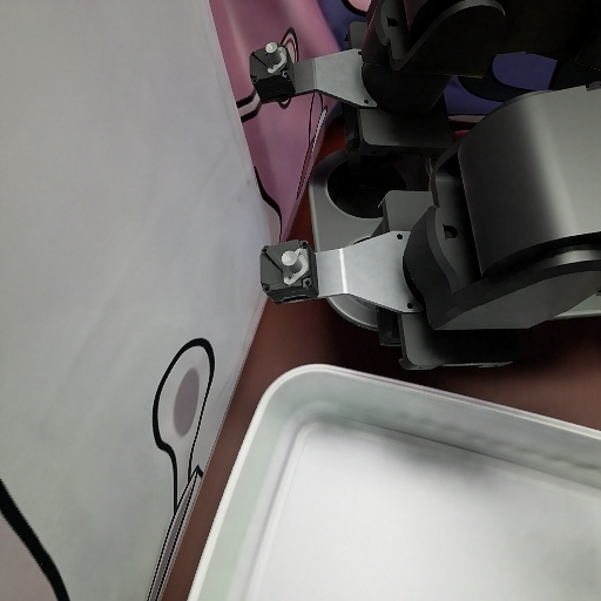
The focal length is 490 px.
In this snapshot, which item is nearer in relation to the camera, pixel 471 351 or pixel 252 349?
pixel 471 351

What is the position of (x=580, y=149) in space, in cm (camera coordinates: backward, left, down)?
(-17.3, -9.8, -5.3)

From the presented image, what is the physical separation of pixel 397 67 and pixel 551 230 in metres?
0.165

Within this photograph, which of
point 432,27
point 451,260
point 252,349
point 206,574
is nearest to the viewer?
point 451,260

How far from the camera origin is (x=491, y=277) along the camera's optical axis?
19.6 cm

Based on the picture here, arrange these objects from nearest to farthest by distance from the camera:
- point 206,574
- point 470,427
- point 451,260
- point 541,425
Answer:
point 451,260, point 206,574, point 541,425, point 470,427

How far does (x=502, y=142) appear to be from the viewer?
18.5 cm

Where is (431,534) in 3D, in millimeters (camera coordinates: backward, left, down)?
(-415, -110, 196)

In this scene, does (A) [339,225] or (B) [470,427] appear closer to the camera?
(A) [339,225]

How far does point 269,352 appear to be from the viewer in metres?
0.518

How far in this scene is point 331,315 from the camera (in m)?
0.533

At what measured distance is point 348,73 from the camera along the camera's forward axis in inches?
13.31

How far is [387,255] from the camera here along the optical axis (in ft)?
0.876

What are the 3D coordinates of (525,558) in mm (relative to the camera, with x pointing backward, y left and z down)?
(-399, -182, 208)

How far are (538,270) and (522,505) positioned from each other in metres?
0.321

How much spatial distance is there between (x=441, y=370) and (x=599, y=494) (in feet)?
0.536

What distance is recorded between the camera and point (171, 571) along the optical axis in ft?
1.389

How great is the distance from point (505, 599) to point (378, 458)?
0.142 metres

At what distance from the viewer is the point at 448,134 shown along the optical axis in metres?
0.344

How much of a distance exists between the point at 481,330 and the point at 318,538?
25.6cm

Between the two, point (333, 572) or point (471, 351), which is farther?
point (333, 572)

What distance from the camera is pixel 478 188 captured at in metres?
0.194

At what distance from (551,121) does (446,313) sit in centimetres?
8.7
